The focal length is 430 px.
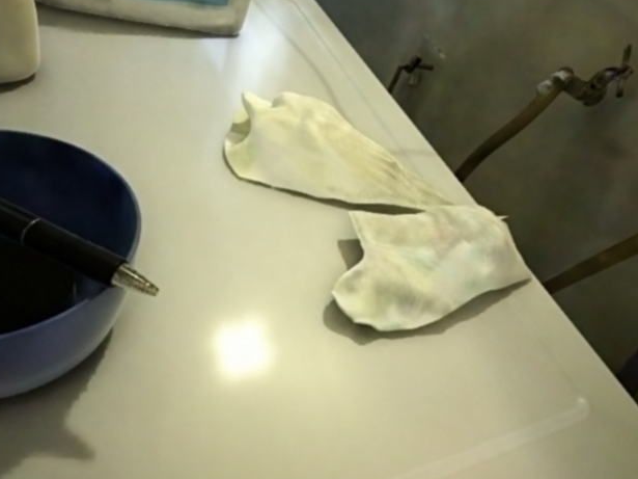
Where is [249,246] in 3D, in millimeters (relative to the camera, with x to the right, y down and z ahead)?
(-42, 4, 262)

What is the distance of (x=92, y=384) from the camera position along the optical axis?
0.180m

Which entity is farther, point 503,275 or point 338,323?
point 503,275

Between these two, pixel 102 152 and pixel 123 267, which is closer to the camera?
pixel 123 267

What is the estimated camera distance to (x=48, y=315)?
0.580ft

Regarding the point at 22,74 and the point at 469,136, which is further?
the point at 469,136

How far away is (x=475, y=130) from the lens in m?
0.715

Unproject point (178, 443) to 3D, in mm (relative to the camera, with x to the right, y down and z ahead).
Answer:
(-57, 83, 176)

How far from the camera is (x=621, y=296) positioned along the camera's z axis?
21.28 inches

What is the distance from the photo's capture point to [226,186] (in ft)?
0.958

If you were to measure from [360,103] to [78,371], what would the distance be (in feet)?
1.191

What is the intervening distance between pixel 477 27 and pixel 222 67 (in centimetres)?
48.8

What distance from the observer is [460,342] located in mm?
265

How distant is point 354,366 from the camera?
9.00 inches

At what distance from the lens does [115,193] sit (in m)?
0.198

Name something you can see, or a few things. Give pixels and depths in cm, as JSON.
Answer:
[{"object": "crumpled white cloth", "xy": [336, 155], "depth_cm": 30.6}, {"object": "off-white cloth", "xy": [386, 286], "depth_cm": 25.3}, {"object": "black pen", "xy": [19, 233], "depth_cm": 14.6}]

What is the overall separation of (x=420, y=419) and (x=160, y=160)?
224 mm

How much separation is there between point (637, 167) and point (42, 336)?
61.4cm
